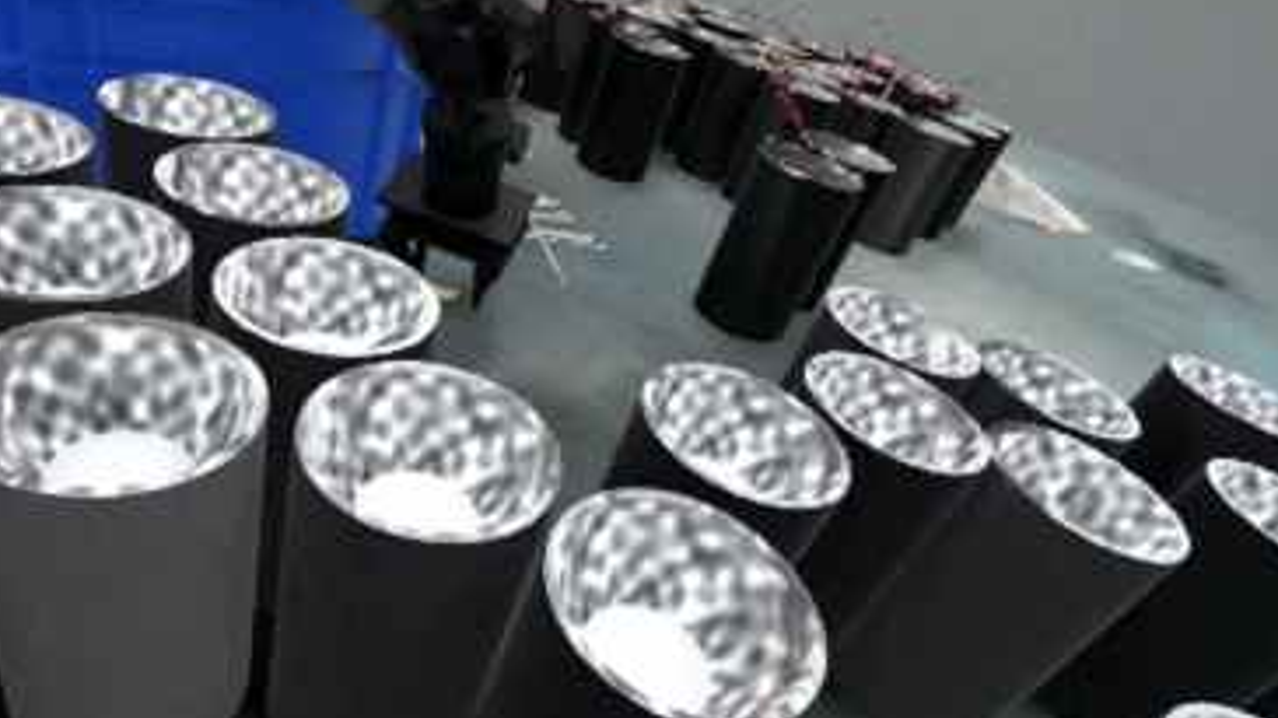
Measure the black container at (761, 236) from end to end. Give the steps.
Actual span ≈ 18.1 cm
Endpoints: (736, 335), (817, 154)
Apparent span = √((817 - 736)² + (335 - 154)²) = 198 px
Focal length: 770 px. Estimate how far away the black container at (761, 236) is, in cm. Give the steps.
Depth = focal length · actual span / apparent span = 770 · 18.1 / 198 = 70.4 cm
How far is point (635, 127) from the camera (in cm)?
93.4
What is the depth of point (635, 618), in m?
0.266
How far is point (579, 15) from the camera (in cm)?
105.8
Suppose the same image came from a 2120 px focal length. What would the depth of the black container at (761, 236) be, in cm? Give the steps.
Depth = focal length · actual span / apparent span = 2120 · 18.1 / 198 = 193.8 cm
